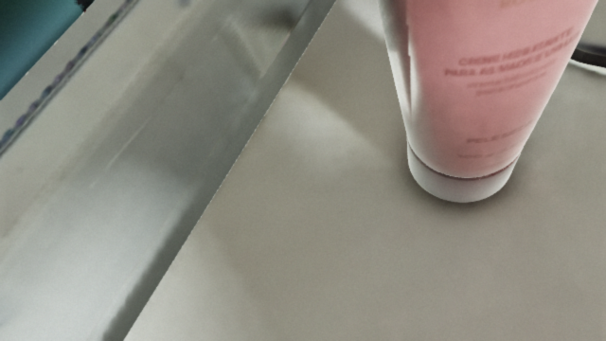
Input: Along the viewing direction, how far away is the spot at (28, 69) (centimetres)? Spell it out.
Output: eight centimetres
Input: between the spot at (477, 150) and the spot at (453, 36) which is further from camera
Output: the spot at (477, 150)
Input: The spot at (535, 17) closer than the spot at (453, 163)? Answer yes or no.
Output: yes
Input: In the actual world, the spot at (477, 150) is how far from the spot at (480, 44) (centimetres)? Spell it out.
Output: four centimetres
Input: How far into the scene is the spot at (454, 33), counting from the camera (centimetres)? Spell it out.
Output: eight centimetres
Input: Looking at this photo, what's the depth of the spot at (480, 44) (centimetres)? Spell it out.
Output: nine centimetres
